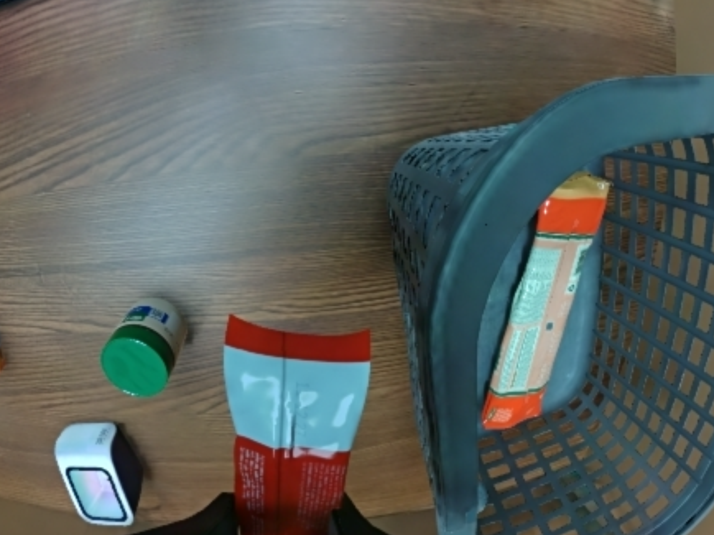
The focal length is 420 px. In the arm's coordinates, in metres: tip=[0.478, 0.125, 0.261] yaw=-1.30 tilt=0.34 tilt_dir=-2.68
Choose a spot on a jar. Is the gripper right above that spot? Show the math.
Jar: pixel (171, 326)
Spot straight below the gripper: (288, 235)
Gap right in the image: about -0.113 m
Gap up in the image: about -0.077 m
Image right, in the arm's axes = (cos(yaw), sin(yaw)) = (cos(-1.30), sin(-1.30)) = (0.267, -0.964)
Image up, in the arm's axes = (-sin(yaw), cos(yaw)) = (0.964, 0.267)
Move = gap right * image right + gap up * image up = -0.113 * (0.267, -0.964) + (-0.077) * (0.964, 0.267) = (-0.104, 0.088) m
New position = tip + move = (0.478, 0.125) + (-0.104, 0.088) = (0.374, 0.213) m
Distance to move = sqrt((-0.104)^2 + 0.088^2) = 0.136 m
Lined up (within 0.02 m)? 0.136 >= 0.02, so no
